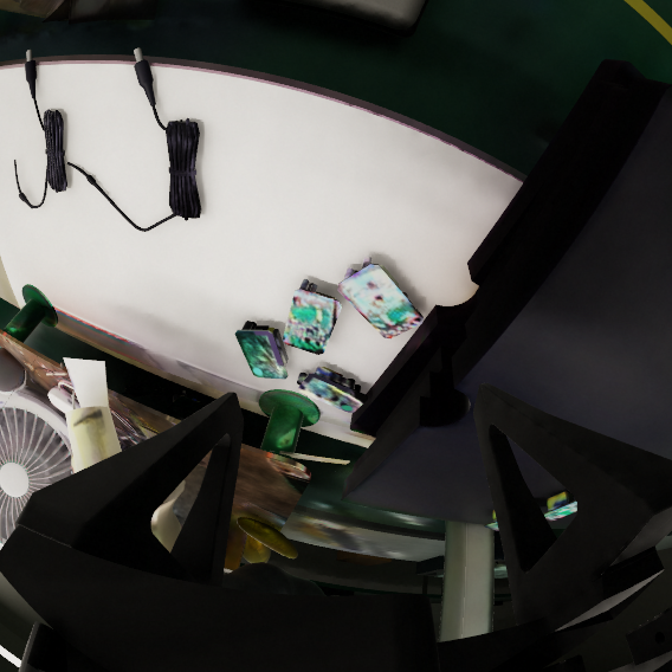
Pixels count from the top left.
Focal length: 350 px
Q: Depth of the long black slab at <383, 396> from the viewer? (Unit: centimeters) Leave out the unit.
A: 32.7
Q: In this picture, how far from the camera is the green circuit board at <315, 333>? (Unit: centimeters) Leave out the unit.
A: 28.9
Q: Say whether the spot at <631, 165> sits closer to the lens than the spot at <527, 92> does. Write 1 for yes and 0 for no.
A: 1
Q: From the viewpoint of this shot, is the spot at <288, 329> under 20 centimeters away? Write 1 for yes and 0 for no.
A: 0
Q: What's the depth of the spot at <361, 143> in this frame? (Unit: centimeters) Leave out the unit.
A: 19.3
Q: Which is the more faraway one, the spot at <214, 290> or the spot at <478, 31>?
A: spot at <478, 31>
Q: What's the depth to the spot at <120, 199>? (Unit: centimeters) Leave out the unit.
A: 24.4
